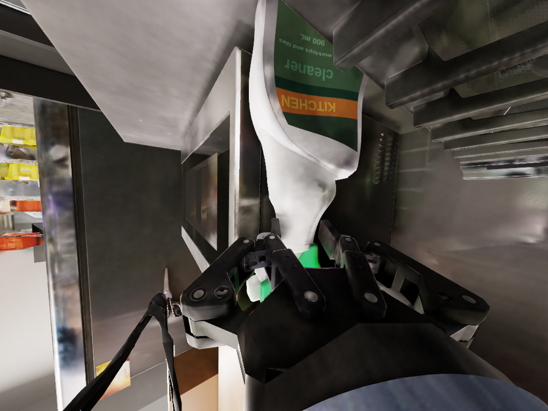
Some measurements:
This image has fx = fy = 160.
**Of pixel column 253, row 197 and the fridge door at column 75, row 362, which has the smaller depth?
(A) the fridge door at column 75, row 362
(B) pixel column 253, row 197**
B

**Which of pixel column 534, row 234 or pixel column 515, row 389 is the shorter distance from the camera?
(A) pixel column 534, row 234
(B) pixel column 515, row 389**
B

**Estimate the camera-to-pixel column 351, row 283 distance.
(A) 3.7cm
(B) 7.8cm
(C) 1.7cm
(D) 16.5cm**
B

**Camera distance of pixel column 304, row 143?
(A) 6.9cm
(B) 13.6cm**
B

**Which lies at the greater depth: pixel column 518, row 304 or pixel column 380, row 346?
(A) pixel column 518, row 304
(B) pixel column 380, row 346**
A

